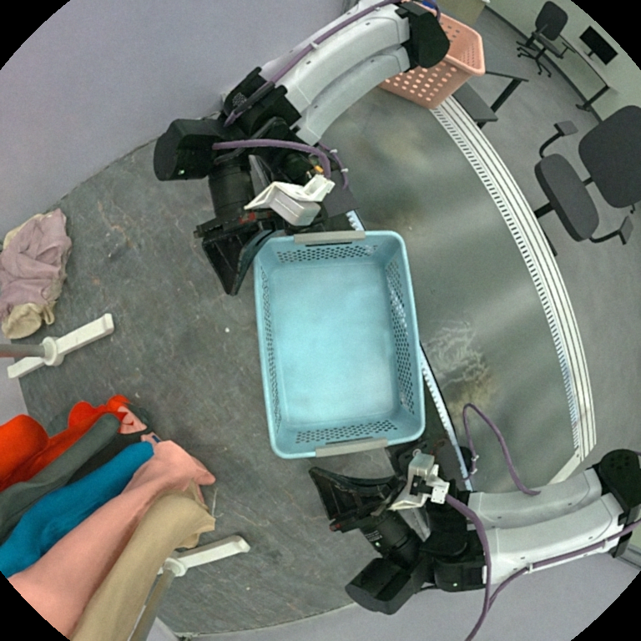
What depth does the camera see the mauve crumpled cloth at (51, 247) at? Measure in inches.
14.1 inches

depth from camera for the clothes rack at (214, 549)
Measure in inches.
14.5 inches

Tell me how far it is between the light blue plastic basket at (340, 379) and the mauve crumpled cloth at (51, 247). Measure in inches.
24.4 inches

